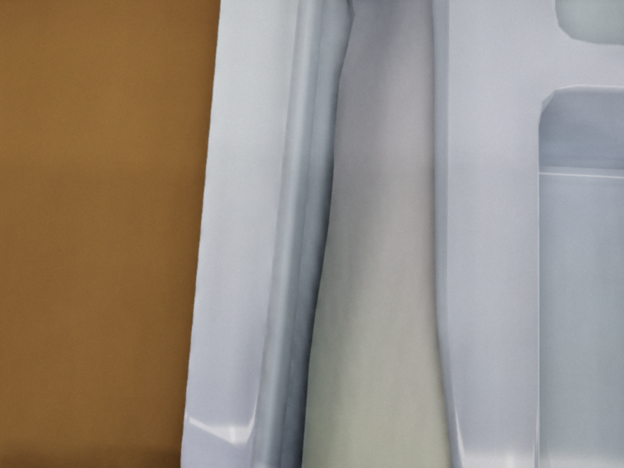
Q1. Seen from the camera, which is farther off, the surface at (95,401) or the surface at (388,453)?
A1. the surface at (95,401)

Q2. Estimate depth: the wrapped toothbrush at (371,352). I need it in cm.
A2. 10.2 centimeters

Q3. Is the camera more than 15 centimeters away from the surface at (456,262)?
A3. no

